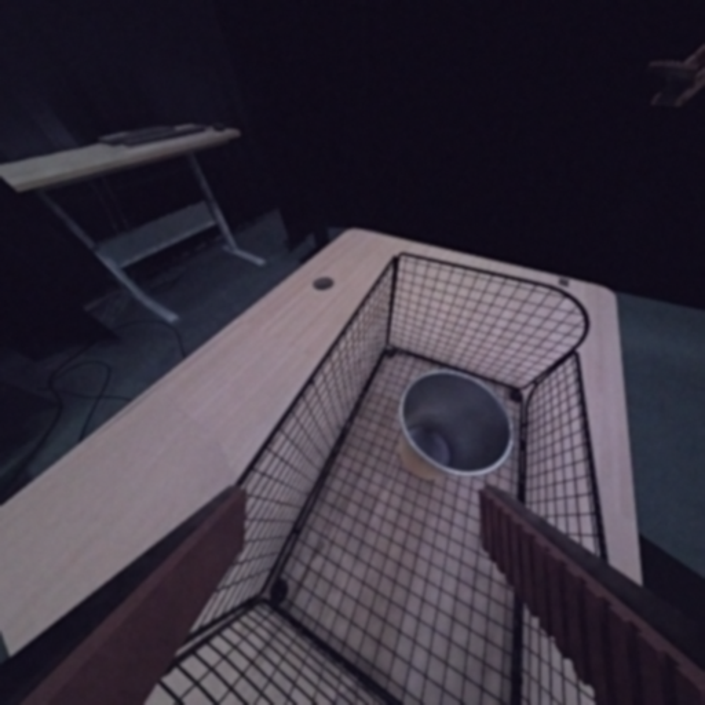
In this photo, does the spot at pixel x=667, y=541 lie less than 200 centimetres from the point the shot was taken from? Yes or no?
yes
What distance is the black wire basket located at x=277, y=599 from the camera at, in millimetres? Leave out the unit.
203
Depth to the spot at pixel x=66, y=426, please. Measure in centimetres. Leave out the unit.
102.1
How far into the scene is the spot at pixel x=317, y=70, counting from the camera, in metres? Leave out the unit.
1.177
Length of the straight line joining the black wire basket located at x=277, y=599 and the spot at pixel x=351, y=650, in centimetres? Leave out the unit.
7.3
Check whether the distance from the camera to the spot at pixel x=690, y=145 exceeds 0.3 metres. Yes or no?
yes
